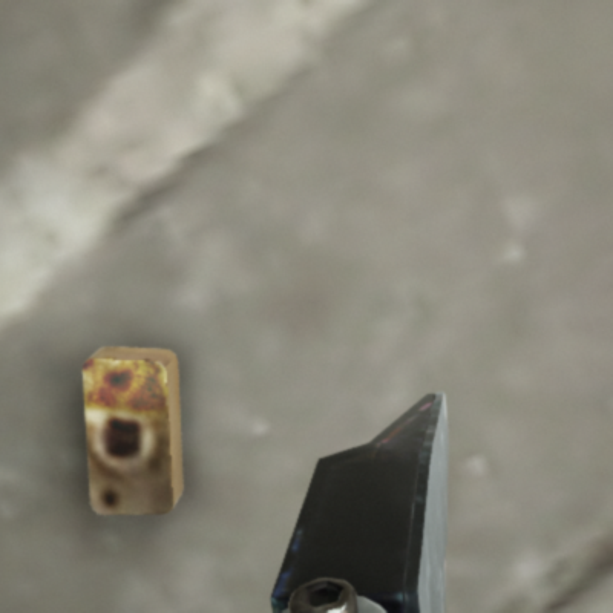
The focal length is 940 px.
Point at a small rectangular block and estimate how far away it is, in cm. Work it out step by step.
Location: (149, 443)
Opposite edges: (129, 347), (136, 514)
Size in pixels = √((136 - 129)² + (514 - 347)²) = 167 px
Actual size ≈ 4.0 cm
Distance from the camera = focal length × actual size / size in pixels = 940 × 4.0 / 167 = 22.5 cm
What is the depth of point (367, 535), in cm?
8.8
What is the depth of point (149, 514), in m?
0.223
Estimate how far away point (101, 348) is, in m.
0.219
